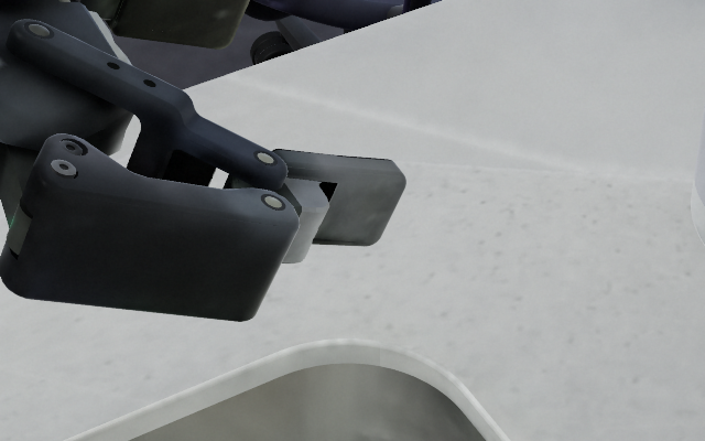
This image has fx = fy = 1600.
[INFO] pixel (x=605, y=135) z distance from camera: 24.2in
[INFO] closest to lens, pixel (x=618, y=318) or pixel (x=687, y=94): pixel (x=618, y=318)
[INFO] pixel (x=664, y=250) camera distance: 22.2in
